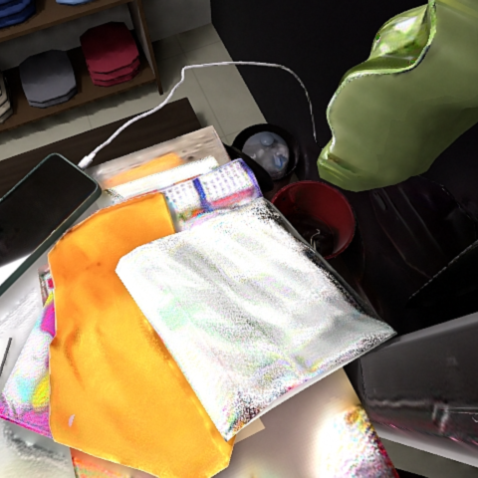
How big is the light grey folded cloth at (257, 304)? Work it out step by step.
True size ≈ 16.6 cm
Edges: (204, 222), (310, 385)
Apparent size = √((310 - 204)² + (385 - 222)²) = 194 px
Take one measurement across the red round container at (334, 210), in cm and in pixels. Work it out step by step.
True size ≈ 30.1 cm
Edges: (291, 183), (349, 243)
Apparent size = √((349 - 291)² + (243 - 183)²) = 83 px
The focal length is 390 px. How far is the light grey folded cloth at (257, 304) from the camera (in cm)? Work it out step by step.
Distance from the camera = focal length × true size / apparent size = 390 × 16.6 / 194 = 33.4 cm
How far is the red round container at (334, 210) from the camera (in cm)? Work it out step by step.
Distance from the camera = focal length × true size / apparent size = 390 × 30.1 / 83 = 141.4 cm
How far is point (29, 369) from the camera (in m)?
0.345
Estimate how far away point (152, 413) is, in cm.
32.4
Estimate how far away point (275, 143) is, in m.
1.563
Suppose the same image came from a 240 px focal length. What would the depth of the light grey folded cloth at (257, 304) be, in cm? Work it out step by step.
Distance from the camera = focal length × true size / apparent size = 240 × 16.6 / 194 = 20.5 cm
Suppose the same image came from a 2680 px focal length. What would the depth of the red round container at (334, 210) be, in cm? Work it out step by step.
Distance from the camera = focal length × true size / apparent size = 2680 × 30.1 / 83 = 971.9 cm
